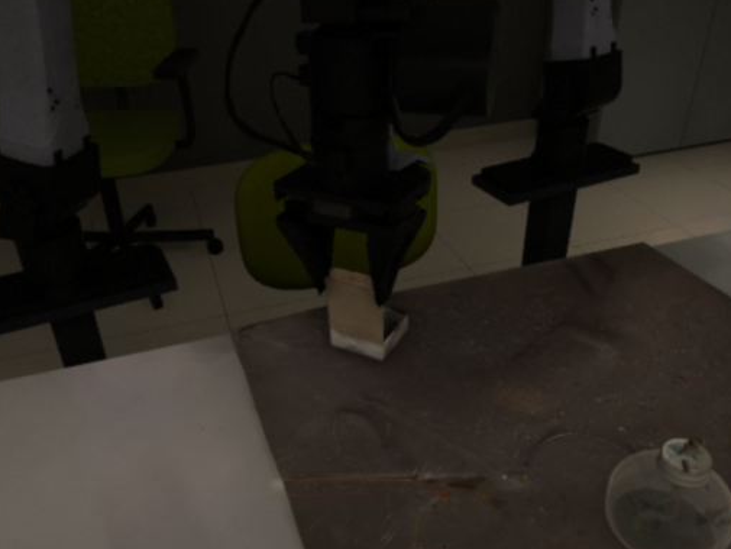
In this image, the depth of the surface at (537,523) is roughly 43 centimetres.
The camera is separated from the surface at (576,241) by 238 centimetres.
The depth of the open cardboard box at pixel (364,316) is 56 centimetres.
The photo places the glass alcohol lamp at pixel (666,527) at a depth of 39 centimetres.
